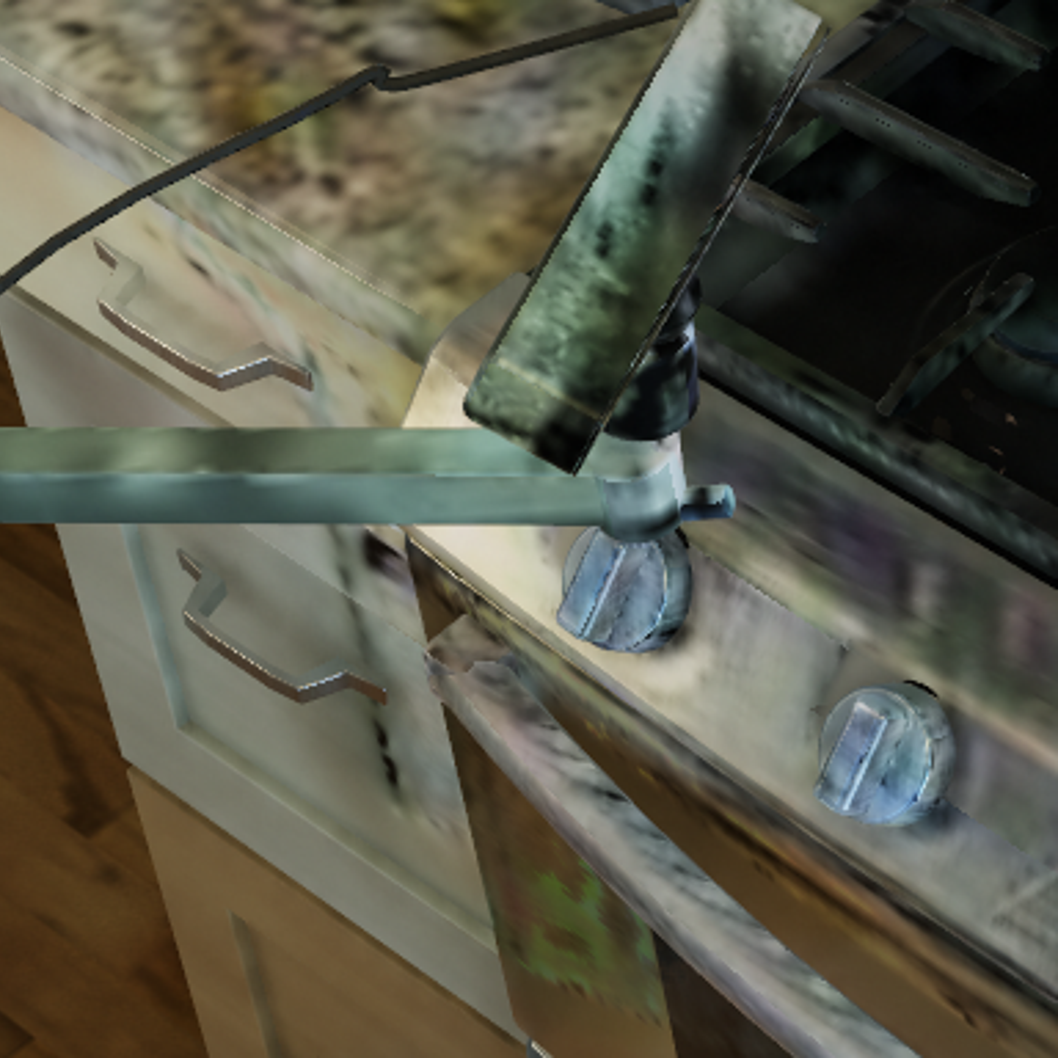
Before I do anything, I need to know how wide the stove knob located at (913, 753) is.
=> 5 centimeters
Depth reading at the stove knob located at (913, 753)?
=> 186 centimeters
